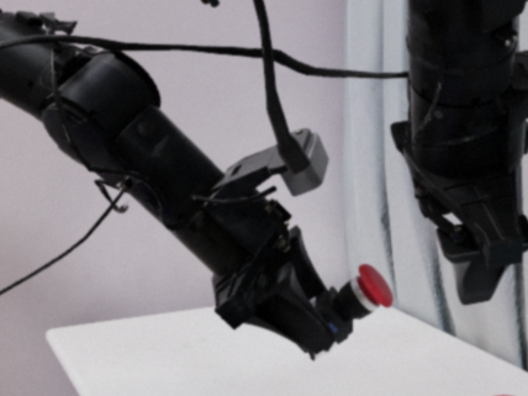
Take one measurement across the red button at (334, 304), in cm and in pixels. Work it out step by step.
Real span ≈ 3.7 cm
Edge pixels: (325, 291), (352, 328)
Span in the image = √((352 - 325)² + (328 - 291)²) = 46 px
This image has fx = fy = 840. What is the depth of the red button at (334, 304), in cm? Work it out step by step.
Depth = focal length × real span / span in the image = 840 × 3.7 / 46 = 67.6 cm
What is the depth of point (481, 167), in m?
0.479
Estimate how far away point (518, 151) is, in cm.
48.1
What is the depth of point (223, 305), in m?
0.543
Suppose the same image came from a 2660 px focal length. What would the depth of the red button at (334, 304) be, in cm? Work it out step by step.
Depth = focal length × real span / span in the image = 2660 × 3.7 / 46 = 214.0 cm
